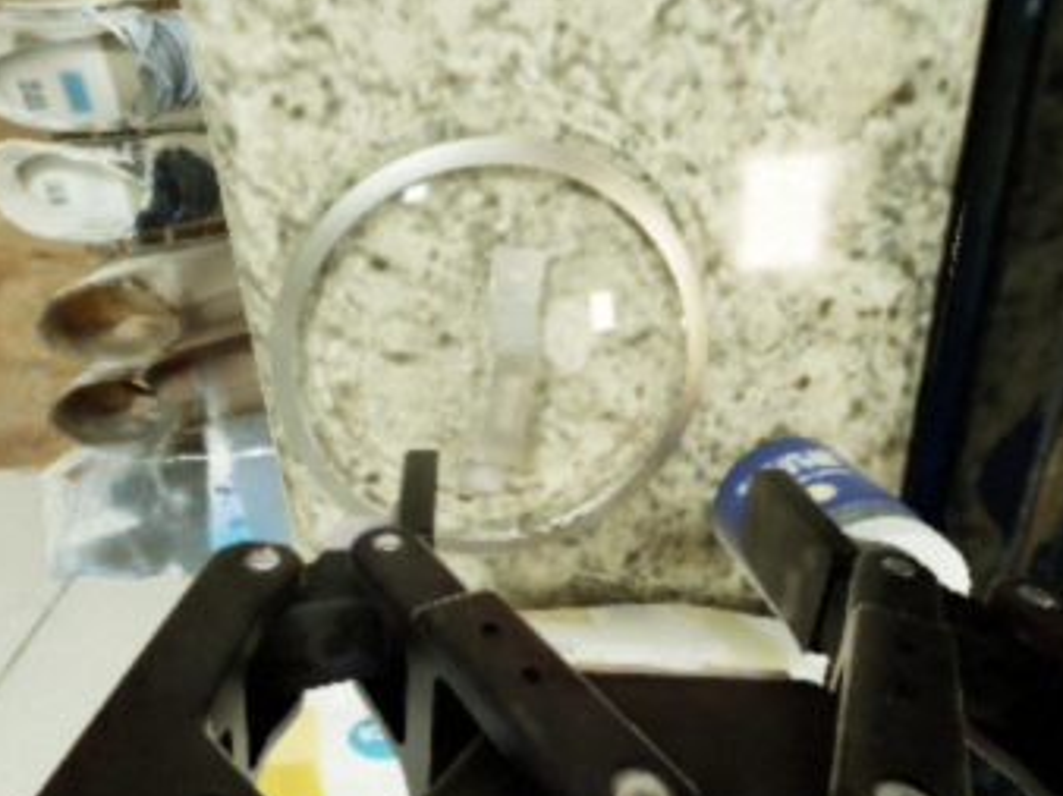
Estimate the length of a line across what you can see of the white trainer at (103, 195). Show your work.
Real size ≈ 8.0 cm
Edges: (99, 139), (107, 238)
Size in the image = √((107 − 99)² + (238 − 139)²) = 99 px
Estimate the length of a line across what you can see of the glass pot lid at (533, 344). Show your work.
Real size ≈ 17.4 cm
Edges: (270, 344), (707, 344)
Size in the image = 707 − 270 = 437 px
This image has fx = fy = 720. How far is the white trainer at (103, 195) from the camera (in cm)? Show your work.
Distance from the camera = focal length × real size / size in the image = 720 × 8.0 / 99 = 58.2 cm
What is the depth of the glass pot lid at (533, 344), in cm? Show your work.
Distance from the camera = focal length × real size / size in the image = 720 × 17.4 / 437 = 28.7 cm
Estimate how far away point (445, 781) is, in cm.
7.7
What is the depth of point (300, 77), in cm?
25.1
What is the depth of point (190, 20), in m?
0.242
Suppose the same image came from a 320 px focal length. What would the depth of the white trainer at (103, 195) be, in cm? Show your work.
Distance from the camera = focal length × real size / size in the image = 320 × 8.0 / 99 = 25.9 cm
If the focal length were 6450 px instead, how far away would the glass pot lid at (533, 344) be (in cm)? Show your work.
Distance from the camera = focal length × real size / size in the image = 6450 × 17.4 / 437 = 256.8 cm
